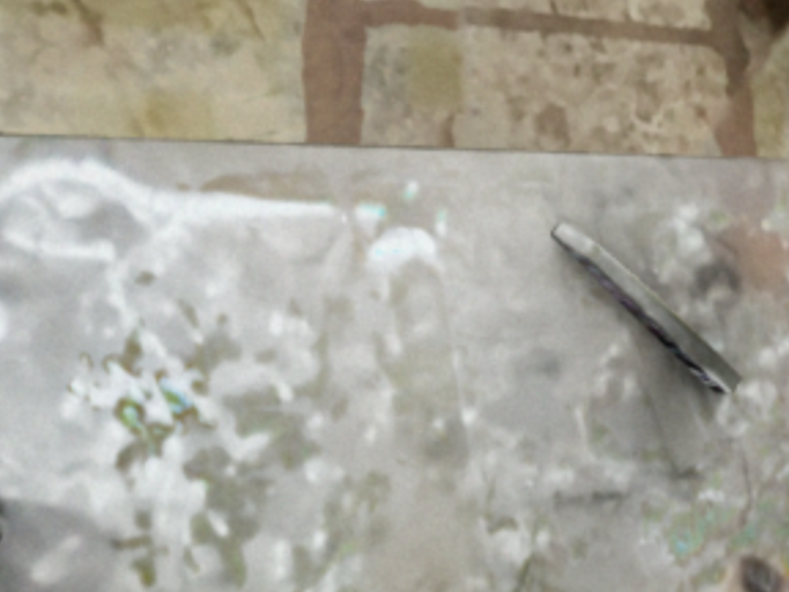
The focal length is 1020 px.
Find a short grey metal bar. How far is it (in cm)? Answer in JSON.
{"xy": [705, 365], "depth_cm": 61.9}
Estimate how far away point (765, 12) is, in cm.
171.3
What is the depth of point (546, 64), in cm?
155.1
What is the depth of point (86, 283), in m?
0.524
